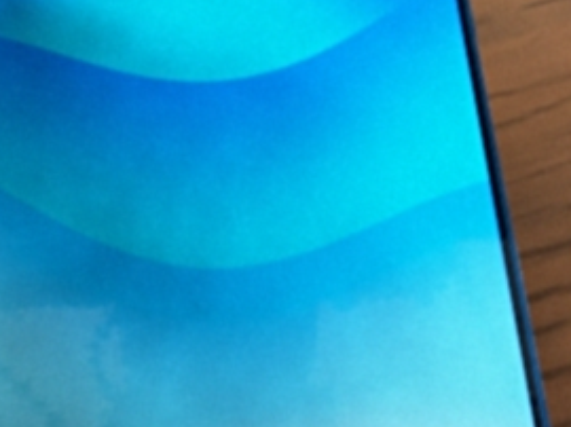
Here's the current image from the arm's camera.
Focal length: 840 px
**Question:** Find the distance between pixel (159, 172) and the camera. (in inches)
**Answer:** The camera is 4.3 inches from pixel (159, 172).

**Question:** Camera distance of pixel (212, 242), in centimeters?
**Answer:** The depth is 10.7 centimeters.

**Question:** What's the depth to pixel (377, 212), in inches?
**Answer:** It's about 4.3 inches away.

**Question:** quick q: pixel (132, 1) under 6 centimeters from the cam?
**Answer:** no

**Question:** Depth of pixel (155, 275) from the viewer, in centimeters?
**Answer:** That's 10.5 centimeters.

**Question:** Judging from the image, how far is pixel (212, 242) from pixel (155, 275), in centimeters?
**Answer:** roughly 0.8 centimeters

